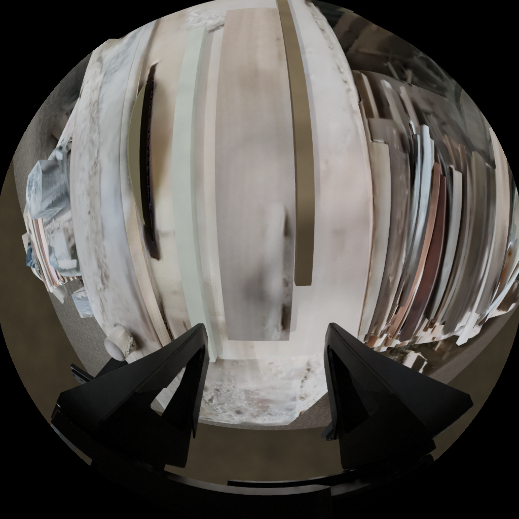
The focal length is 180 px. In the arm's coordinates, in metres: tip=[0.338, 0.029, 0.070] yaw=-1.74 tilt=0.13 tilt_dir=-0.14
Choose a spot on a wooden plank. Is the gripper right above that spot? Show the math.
Wooden plank: pixel (257, 158)
Spot straight below the gripper: (265, 302)
Gap right in the picture ≈ -0.004 m
Gap up in the picture ≈ 0.098 m
Picture right, in the arm's axes = (cos(yaw), sin(yaw)) = (cos(-1.74), sin(-1.74)) = (-0.168, -0.986)
Picture up, in the arm's axes = (-sin(yaw), cos(yaw)) = (0.986, -0.168)
Move = gap right × picture right + gap up × picture up = -0.004 × (-0.168, -0.986) + 0.098 × (0.986, -0.168) = (0.097, -0.013) m
New position = tip + move = (0.338, 0.029) + (0.097, -0.013) = (0.435, 0.016) m
Length of the move = √(0.097² + (-0.013)²) = 0.098 m
Lined up (within 0.02 m)? 0.098 ≥ 0.02, so no
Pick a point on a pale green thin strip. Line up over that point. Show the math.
Pale green thin strip: pixel (189, 210)
Spot straight below the gripper: (265, 302)
Gap right in the picture ≈ -0.050 m
Gap up in the picture ≈ 0.066 m
Picture right, in the arm's axes = (cos(yaw), sin(yaw)) = (cos(-1.74), sin(-1.74)) = (-0.168, -0.986)
Picture up, in the arm's axes = (-sin(yaw), cos(yaw)) = (0.986, -0.168)
Move = gap right × picture right + gap up × picture up = -0.050 × (-0.168, -0.986) + 0.066 × (0.986, -0.168) = (0.073, 0.038) m
New position = tip + move = (0.338, 0.029) + (0.073, 0.038) = (0.411, 0.067) m
Length of the move = √(0.073² + 0.038²) = 0.082 m
Lined up to begin with (within 0.02 m)? 0.082 ≥ 0.02, so no
